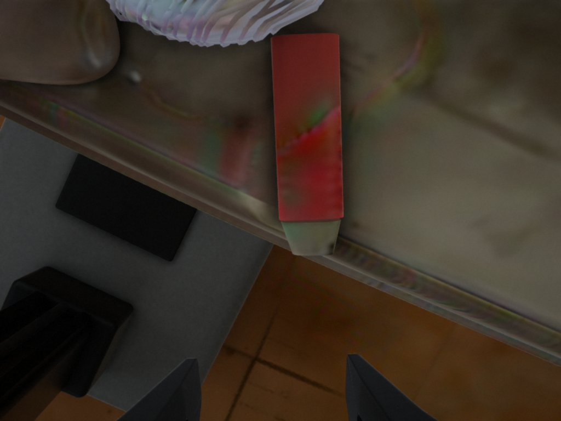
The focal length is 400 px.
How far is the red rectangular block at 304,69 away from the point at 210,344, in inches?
23.9 inches.
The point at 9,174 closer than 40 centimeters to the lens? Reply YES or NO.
NO.
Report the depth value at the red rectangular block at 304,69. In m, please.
0.145 meters.
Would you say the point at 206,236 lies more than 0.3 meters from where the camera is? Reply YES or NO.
YES.
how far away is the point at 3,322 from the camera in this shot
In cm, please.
47.1 centimeters.
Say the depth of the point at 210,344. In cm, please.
67.3 centimeters.
